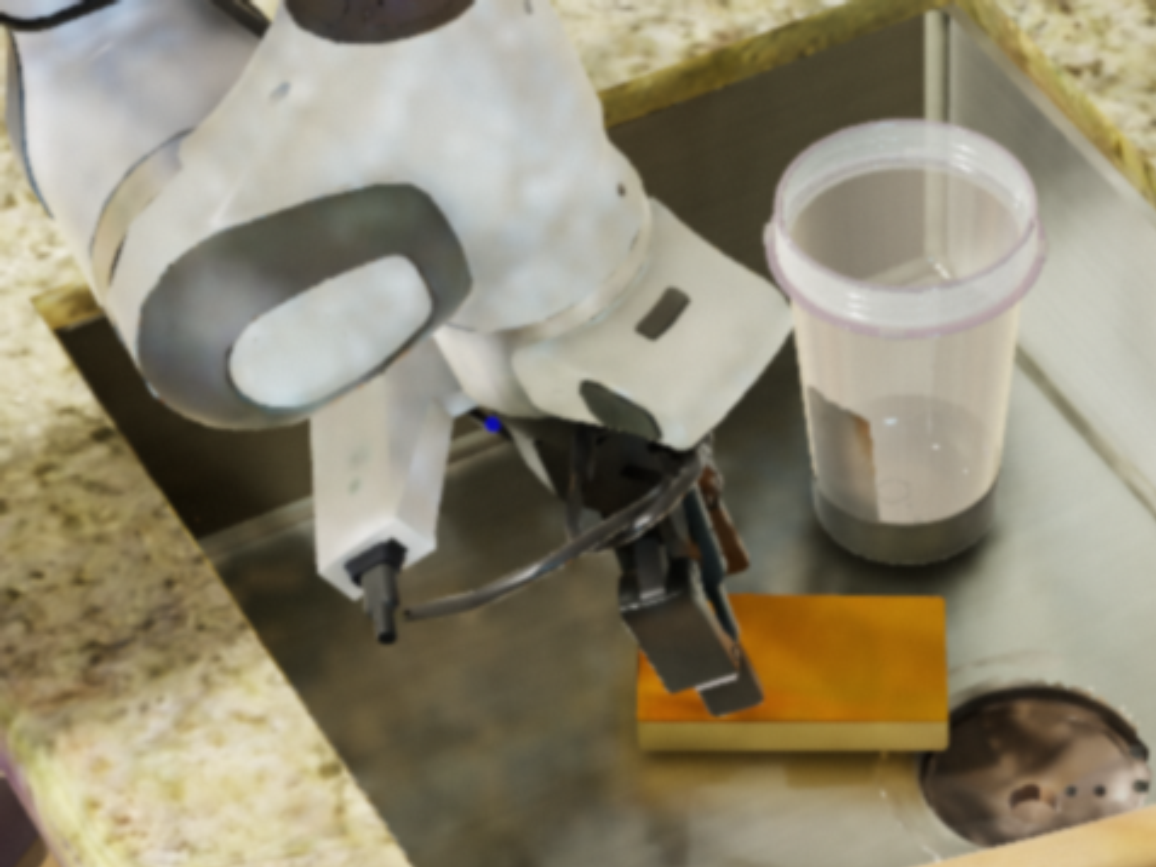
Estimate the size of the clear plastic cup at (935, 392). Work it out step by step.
Actual span ≈ 17.1 cm
Edges: (883, 121), (965, 546)
Apparent span = √((965 − 883)² + (546 − 121)²) = 433 px
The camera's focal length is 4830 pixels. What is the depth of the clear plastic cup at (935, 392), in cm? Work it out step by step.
Distance from the camera = focal length × actual span / apparent span = 4830 × 17.1 / 433 = 190.7 cm
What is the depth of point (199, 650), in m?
1.640
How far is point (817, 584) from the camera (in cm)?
187.8
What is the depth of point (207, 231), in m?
1.558
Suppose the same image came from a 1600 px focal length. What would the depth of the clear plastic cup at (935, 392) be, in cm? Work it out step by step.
Distance from the camera = focal length × actual span / apparent span = 1600 × 17.1 / 433 = 63.2 cm
